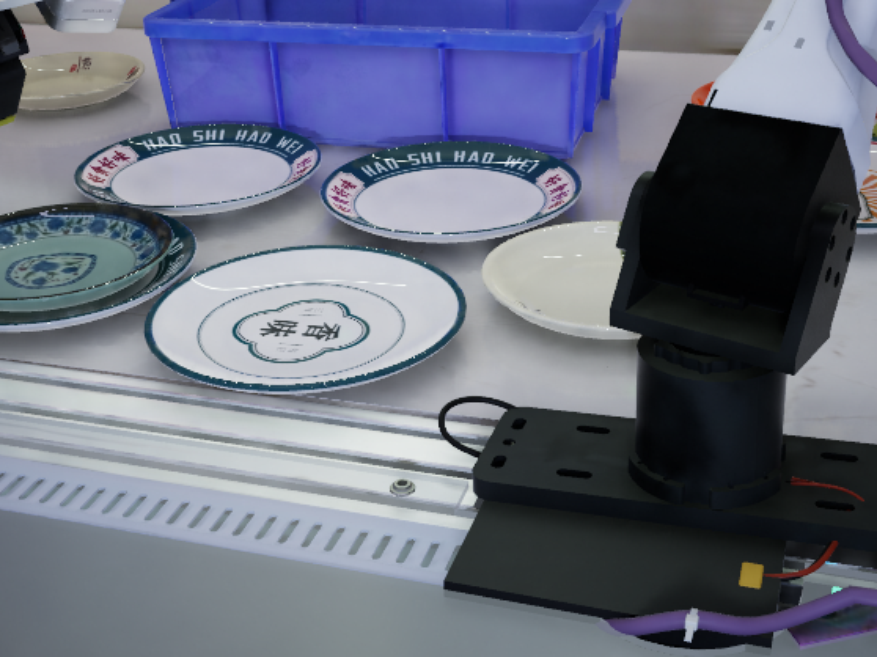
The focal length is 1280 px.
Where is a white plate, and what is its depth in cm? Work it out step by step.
Location: (121, 176)
Opposite edges: (74, 182), (322, 157)
Apparent size = sqrt((322 - 74)^2 + (182 - 157)^2) = 249 px
Real size: about 18.0 cm
Distance from the camera = focal length * real size / apparent size = 1280 * 18.0 / 249 = 92.5 cm
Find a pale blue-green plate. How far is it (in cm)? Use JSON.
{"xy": [82, 244], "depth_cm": 84.0}
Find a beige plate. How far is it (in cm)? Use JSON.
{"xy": [82, 73], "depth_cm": 123.6}
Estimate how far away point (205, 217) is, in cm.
91.0
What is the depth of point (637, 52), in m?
1.256
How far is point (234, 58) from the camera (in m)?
1.023
